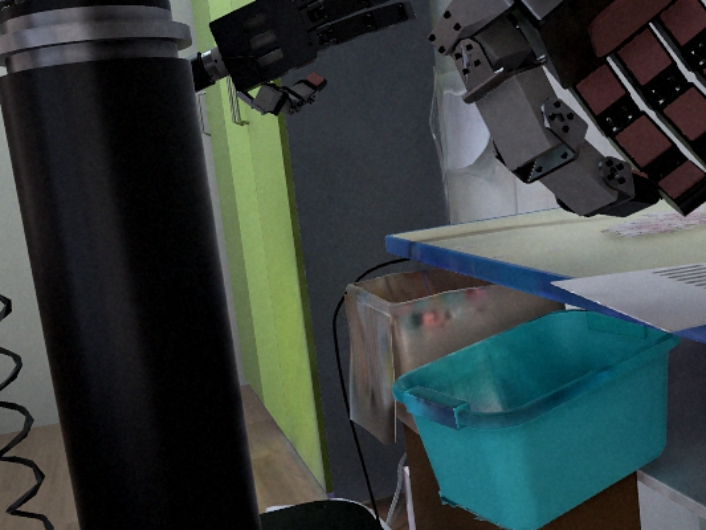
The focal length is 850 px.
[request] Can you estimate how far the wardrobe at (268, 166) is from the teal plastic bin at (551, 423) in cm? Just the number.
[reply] 156.8
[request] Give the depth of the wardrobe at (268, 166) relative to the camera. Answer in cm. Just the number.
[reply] 209.5
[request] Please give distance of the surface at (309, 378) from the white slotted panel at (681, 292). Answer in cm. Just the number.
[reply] 151.7
